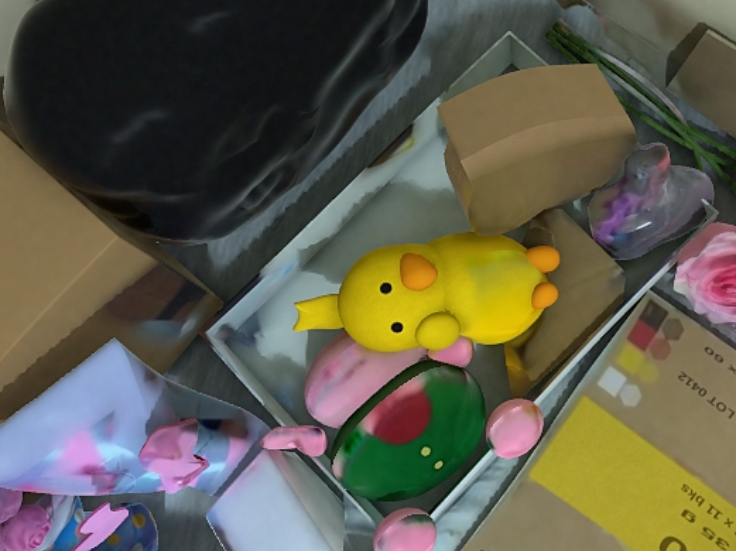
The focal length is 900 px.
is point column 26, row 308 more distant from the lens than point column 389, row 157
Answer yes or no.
No
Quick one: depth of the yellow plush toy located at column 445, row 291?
22.2 inches
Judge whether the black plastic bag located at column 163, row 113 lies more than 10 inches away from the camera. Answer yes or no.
Yes
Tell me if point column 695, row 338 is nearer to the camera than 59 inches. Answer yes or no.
Yes
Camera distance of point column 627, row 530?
23.2 inches
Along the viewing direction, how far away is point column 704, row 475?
23.0 inches
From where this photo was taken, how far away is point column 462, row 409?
22.5 inches
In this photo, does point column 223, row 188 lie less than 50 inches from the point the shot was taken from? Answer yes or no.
Yes
